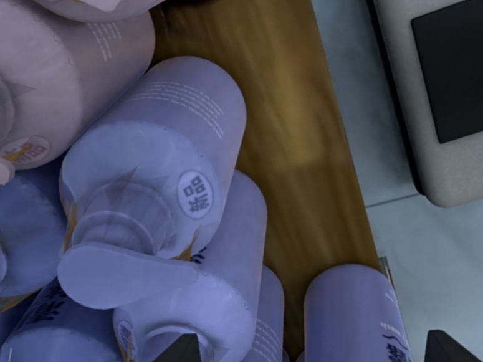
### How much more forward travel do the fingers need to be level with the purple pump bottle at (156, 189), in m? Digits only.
0.122

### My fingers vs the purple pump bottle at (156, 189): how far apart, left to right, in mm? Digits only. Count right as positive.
-65

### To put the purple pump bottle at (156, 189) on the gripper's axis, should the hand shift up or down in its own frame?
down

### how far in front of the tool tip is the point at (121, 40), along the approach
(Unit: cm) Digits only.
22.2

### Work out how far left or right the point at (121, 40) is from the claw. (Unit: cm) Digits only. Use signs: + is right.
-10.1

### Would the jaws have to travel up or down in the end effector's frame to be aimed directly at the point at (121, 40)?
up

